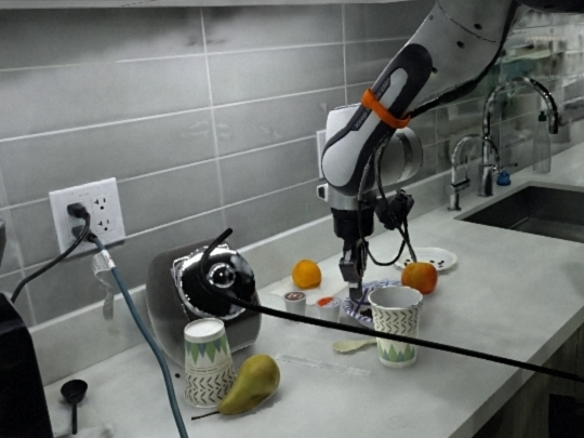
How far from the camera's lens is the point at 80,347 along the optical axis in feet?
3.40

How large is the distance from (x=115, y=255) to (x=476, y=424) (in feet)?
2.20

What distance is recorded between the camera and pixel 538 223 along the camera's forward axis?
6.426 feet

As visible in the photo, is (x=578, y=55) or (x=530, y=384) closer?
(x=530, y=384)

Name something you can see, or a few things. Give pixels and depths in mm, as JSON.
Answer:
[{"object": "green pear", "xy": [249, 381], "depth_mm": 883}]

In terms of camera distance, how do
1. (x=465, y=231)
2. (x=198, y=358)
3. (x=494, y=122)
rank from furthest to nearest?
(x=494, y=122)
(x=465, y=231)
(x=198, y=358)

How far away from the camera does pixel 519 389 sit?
0.97 m

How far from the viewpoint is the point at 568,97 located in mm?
2384

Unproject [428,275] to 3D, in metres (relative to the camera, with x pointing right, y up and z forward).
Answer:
(0.281, -0.115, 1.182)

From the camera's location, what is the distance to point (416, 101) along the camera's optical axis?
31.35 inches

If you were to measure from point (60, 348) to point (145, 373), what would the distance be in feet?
0.48

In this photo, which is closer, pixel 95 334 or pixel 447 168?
pixel 95 334

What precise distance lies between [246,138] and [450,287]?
0.54 meters

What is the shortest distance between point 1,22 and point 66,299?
0.45m

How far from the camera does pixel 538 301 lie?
1.13m

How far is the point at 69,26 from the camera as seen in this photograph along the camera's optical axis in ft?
3.11

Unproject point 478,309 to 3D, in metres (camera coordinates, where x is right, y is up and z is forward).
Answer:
(0.364, -0.177, 1.121)

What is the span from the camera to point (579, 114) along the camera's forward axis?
2.50 metres
